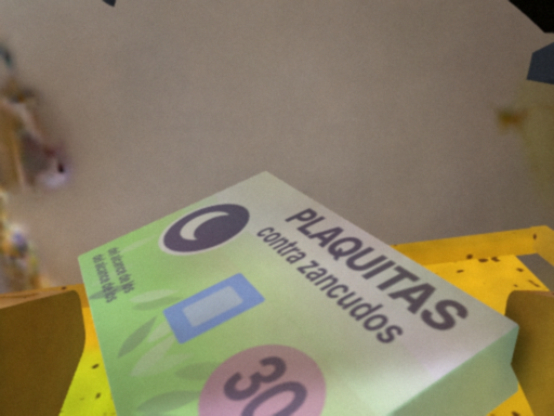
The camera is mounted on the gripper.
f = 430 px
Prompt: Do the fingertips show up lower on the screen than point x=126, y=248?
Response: Yes.

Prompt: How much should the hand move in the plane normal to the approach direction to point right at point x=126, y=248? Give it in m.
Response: 0.062 m left, 0.013 m down.

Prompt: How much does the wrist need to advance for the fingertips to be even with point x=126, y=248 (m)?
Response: 0.066 m.

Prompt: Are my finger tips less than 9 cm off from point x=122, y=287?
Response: Yes.

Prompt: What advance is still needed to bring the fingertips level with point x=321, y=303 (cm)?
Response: 1.1 cm.

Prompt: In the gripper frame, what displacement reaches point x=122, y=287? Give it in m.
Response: 0.054 m left, 0.016 m down, 0.039 m forward.

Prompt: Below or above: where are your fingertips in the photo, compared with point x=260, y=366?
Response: Above.

